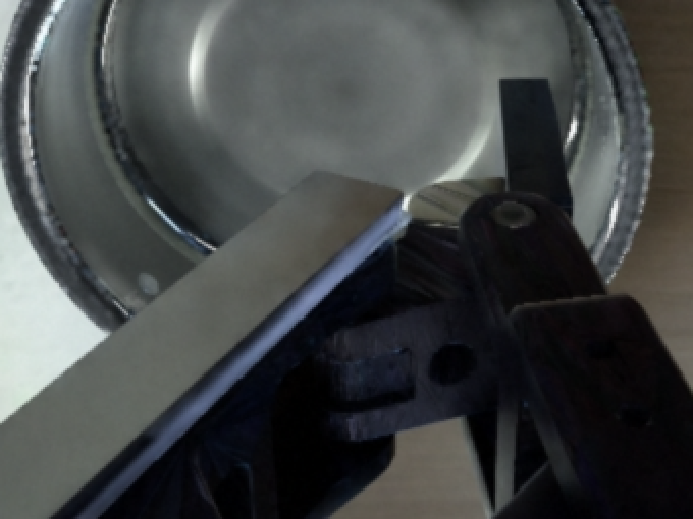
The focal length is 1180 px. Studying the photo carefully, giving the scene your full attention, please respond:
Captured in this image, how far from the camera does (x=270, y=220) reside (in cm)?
11.4

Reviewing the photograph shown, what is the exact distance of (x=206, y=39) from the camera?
20.2 centimetres

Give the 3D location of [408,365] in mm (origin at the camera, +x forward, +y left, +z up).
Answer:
(124, -7, -11)

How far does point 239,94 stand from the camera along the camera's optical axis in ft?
0.68

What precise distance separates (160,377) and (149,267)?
11.9cm

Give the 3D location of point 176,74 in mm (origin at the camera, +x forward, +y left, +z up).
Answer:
(207, 29, 32)

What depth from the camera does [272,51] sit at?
20.3 cm

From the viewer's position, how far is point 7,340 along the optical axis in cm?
114.1

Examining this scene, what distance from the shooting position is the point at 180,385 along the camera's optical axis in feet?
0.31

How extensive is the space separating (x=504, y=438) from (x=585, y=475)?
24 mm

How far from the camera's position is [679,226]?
0.22 m

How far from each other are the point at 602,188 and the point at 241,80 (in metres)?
0.07

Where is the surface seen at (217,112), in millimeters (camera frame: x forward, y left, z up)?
(210, 23, 26)

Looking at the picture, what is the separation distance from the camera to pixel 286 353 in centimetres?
10.6

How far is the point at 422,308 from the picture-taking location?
0.12 m

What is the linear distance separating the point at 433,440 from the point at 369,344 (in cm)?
13.5
